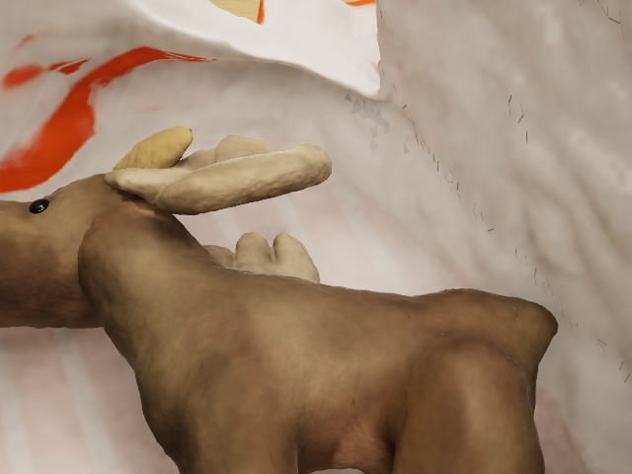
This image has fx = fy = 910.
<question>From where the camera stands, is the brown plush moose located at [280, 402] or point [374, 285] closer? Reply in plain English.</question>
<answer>Looking at the brown plush moose located at [280, 402] and point [374, 285], the camera sits closer to the brown plush moose located at [280, 402].</answer>
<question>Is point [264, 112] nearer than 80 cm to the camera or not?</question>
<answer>Yep</answer>
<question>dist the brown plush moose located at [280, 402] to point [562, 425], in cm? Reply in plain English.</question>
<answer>Point [562, 425] lies at a distance from the brown plush moose located at [280, 402] of about 10.1 cm.</answer>
